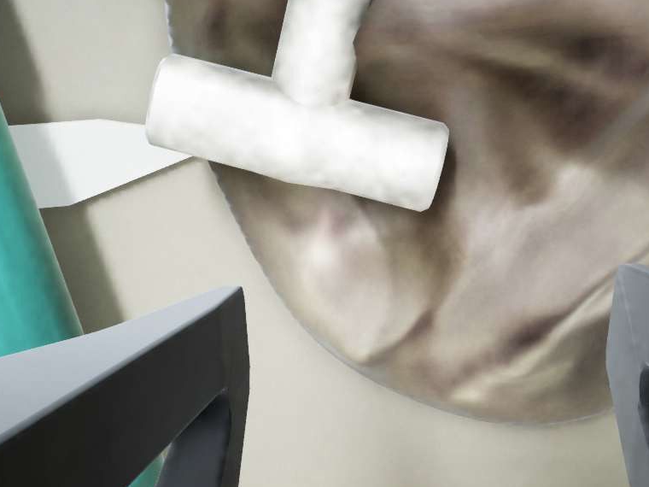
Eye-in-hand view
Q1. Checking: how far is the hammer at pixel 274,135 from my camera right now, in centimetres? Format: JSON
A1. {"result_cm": 19.2}

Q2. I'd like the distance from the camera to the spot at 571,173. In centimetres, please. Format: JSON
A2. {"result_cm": 20.2}

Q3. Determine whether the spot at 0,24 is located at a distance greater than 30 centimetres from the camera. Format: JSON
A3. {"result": false}

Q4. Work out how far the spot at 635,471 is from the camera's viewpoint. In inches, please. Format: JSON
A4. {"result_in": 4.0}

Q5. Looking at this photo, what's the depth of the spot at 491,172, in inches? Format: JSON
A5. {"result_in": 8.0}

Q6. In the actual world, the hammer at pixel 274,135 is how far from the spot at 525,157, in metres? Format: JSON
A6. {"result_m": 0.055}

